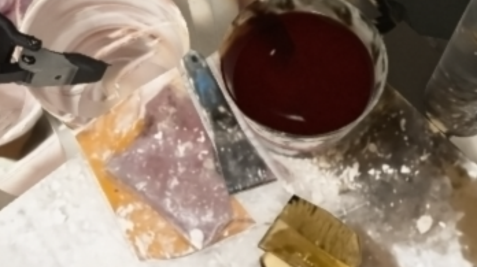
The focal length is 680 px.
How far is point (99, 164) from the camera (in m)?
0.727
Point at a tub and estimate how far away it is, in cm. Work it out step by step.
Pixel: (318, 47)
Edges: (245, 8), (358, 121)
Size in the image = sqrt((358 - 245)^2 + (121 - 8)^2) = 160 px
Actual size ≈ 17.1 cm
Distance from the camera = focal length * actual size / size in the image = 680 * 17.1 / 160 = 72.7 cm
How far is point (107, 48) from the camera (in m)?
1.209
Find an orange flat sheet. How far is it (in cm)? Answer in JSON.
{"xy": [151, 240], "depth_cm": 70.6}
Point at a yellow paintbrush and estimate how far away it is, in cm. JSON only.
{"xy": [320, 263], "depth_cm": 70.3}
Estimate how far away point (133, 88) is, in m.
1.242
